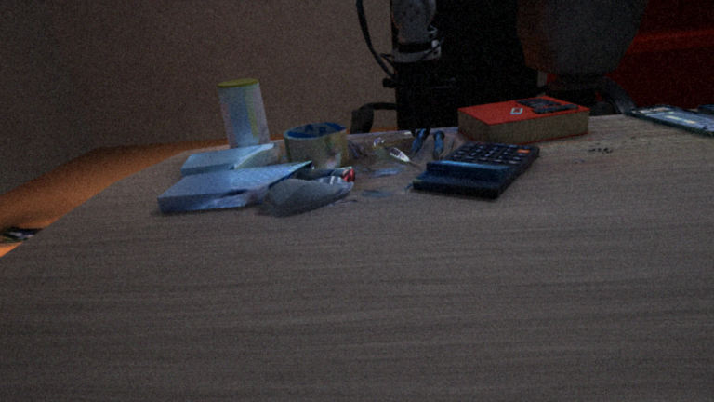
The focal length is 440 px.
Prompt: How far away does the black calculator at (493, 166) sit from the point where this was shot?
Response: approximately 530 mm

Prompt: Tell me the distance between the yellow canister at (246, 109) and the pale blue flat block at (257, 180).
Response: approximately 170 mm

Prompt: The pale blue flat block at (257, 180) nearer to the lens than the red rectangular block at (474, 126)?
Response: yes

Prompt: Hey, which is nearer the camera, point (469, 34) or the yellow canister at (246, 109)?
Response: the yellow canister at (246, 109)

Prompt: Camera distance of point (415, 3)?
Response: approximately 570 mm

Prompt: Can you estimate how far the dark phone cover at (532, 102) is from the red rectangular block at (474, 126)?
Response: approximately 112 mm

